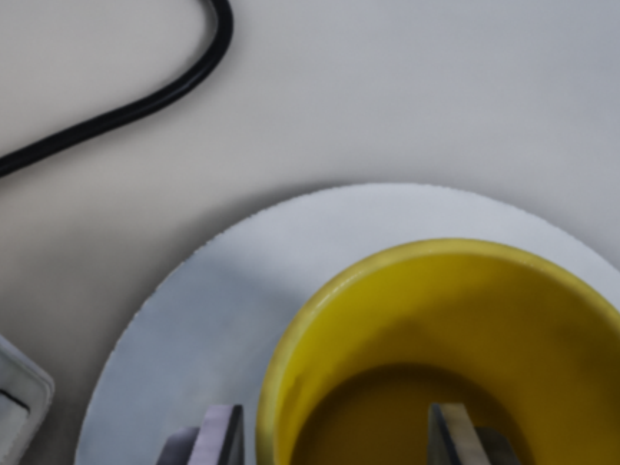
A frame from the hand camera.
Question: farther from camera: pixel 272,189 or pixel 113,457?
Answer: pixel 272,189

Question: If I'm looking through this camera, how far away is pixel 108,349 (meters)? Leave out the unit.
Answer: 0.256

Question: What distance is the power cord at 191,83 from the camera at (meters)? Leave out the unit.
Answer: 0.292

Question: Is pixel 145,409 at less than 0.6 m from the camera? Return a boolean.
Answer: True

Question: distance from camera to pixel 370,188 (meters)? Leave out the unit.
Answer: 0.259

